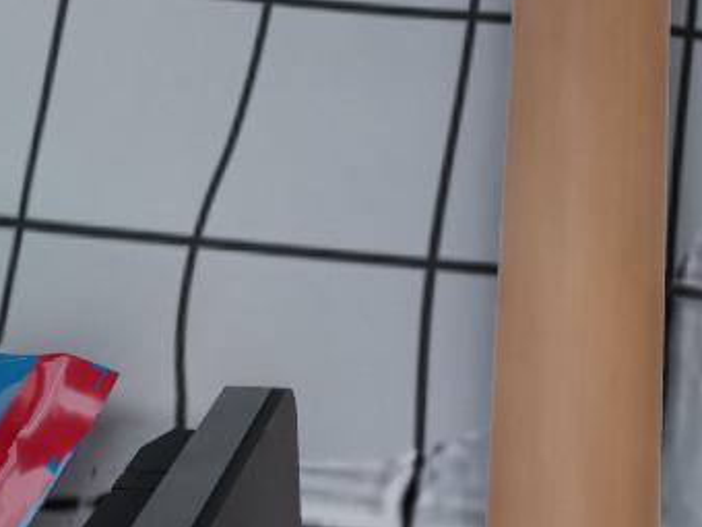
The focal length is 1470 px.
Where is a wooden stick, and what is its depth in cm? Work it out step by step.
Pixel: (595, 325)
Endpoints: (496, 323), (664, 328)
Size in pixels = √((664 − 496)² + (328 − 323)²) = 168 px
Actual size ≈ 2.6 cm
Depth = focal length × actual size ÷ size in pixels = 1470 × 2.6 ÷ 168 = 22.8 cm
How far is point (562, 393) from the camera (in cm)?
21.5
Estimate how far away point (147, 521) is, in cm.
12.3
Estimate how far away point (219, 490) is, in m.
0.129
